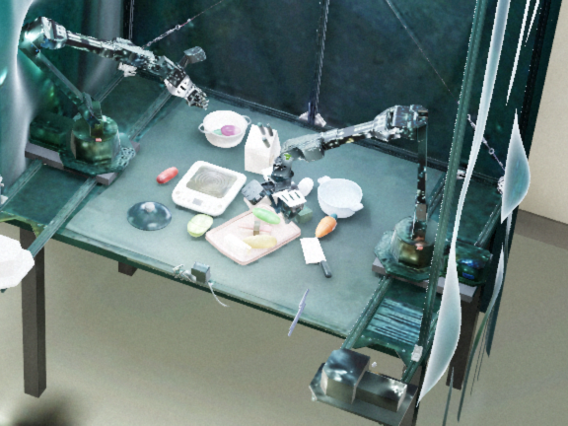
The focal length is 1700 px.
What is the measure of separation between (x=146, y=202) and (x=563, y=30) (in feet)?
5.022

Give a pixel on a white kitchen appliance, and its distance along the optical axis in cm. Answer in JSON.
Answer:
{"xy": [202, 179], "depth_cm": 462.0}

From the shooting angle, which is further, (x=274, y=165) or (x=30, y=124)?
(x=30, y=124)

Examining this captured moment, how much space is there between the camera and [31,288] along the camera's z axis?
476.7 centimetres

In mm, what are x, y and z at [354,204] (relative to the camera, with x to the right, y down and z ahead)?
(192, -23, 4635)

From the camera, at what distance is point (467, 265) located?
171.06 inches

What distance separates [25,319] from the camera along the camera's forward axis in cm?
485.5

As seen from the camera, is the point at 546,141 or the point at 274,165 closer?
the point at 274,165

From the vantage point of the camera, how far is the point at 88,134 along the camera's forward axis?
461.7 cm

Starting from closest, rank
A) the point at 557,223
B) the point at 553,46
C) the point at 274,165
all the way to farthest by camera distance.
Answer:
1. the point at 274,165
2. the point at 553,46
3. the point at 557,223

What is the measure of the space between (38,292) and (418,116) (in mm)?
1265

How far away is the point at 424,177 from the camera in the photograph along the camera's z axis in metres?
4.259

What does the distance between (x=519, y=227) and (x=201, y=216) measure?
1.622m

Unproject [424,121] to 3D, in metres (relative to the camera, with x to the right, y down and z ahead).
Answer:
(0.343, -0.222, 4.149)

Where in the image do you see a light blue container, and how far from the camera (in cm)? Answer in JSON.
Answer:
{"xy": [329, 191], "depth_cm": 465.2}

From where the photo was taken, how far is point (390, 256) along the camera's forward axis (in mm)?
4421

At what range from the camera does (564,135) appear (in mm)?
5508

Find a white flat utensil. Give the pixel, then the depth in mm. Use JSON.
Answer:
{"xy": [310, 250], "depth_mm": 4470}

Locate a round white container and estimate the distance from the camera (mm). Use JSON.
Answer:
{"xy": [212, 118], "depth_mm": 4840}

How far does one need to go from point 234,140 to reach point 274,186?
48.2 cm

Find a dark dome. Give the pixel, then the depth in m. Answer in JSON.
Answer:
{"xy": [141, 213], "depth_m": 4.517}

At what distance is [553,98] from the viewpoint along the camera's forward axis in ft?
17.854
